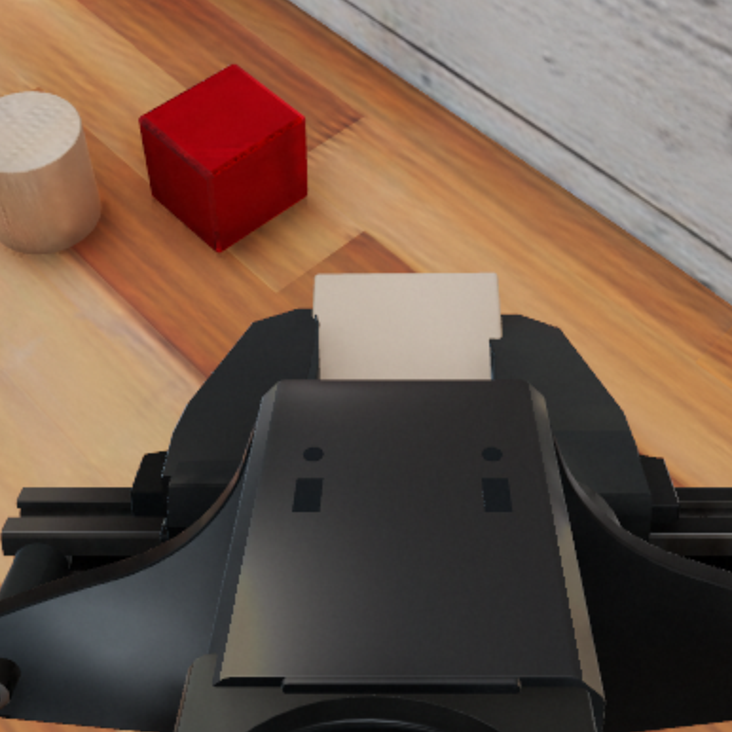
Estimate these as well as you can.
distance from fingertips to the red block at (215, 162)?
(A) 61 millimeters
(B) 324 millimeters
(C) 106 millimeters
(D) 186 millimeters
C
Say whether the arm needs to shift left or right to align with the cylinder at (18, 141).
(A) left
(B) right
A
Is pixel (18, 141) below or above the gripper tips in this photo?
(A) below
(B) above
B
